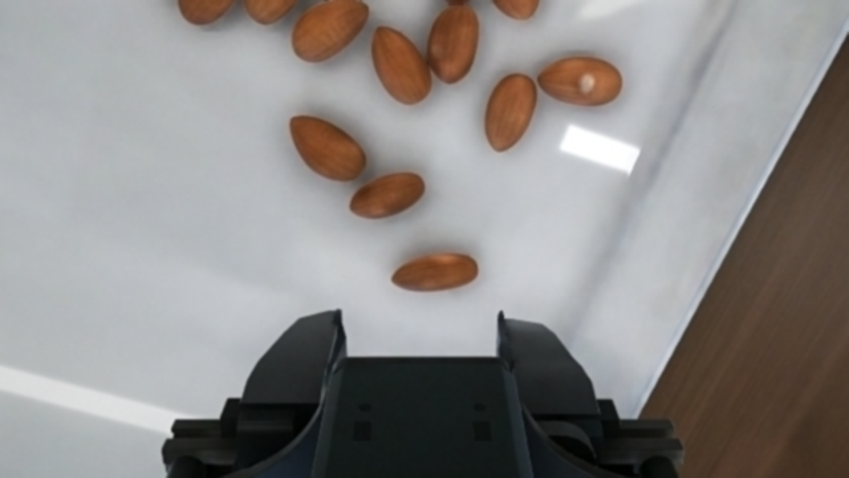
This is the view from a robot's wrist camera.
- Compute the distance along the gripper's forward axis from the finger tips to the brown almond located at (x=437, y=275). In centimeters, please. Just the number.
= 2.6
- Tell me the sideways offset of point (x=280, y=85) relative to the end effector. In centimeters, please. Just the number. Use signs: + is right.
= -3.5
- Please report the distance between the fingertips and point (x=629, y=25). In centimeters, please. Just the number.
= 9.5
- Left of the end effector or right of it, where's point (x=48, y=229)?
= left
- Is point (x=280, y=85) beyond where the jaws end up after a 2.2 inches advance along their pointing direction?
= No.
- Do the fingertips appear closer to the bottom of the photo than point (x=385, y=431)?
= No.
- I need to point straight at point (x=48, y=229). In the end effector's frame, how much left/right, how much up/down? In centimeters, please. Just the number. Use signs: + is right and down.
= [-10.1, -2.0]
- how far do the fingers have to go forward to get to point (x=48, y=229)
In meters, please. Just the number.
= 0.031
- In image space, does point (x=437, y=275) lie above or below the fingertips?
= Above.
